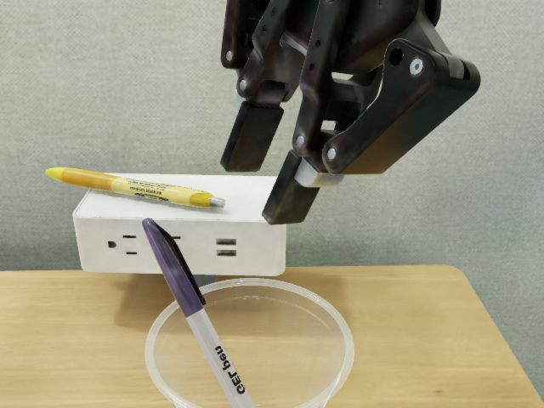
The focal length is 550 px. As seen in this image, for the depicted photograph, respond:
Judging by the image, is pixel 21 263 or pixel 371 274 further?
pixel 21 263

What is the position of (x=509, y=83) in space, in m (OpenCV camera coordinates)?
(0.211, -0.107, 0.488)

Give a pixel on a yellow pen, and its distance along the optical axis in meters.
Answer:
[69,178], 0.385 meters

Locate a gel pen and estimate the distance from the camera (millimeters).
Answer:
(172, 263), 282 millimeters

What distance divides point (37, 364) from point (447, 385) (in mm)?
259

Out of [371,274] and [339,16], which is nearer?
[339,16]

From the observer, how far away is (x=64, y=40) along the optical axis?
455 millimetres

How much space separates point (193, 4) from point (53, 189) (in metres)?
0.212

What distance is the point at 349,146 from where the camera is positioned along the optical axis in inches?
8.00

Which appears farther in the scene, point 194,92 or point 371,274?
point 194,92

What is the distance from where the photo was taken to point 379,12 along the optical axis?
0.194m

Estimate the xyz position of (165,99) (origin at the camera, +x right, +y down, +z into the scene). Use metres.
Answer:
(-0.093, -0.092, 0.479)

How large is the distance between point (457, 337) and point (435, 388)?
0.181ft

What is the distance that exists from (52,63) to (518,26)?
0.397 m

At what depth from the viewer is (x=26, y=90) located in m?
0.470

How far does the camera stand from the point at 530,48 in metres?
0.476

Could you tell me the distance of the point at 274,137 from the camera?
1.635 feet

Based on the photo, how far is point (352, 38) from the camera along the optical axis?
0.204 metres

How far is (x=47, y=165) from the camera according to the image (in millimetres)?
499
